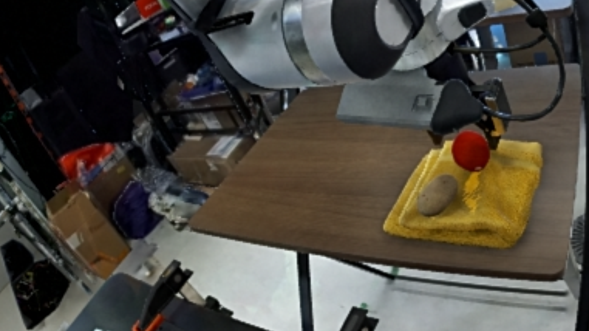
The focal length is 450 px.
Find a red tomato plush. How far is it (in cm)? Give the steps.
Location: (467, 155)
Edges: (470, 131), (470, 171)
Size in pixels = 171 − 131 = 40 px
Real size ≈ 5.1 cm
Distance from the camera = focal length × real size ÷ size in pixels = 450 × 5.1 ÷ 40 = 57.4 cm
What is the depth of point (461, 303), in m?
1.203
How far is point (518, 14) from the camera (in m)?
0.666
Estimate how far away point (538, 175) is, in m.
0.541
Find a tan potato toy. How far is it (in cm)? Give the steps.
Location: (428, 198)
Edges: (419, 213), (455, 178)
Size in pixels = √((455 − 419)² + (213 − 178)²) = 50 px
Real size ≈ 6.1 cm
Distance from the camera = focal length × real size ÷ size in pixels = 450 × 6.1 ÷ 50 = 54.9 cm
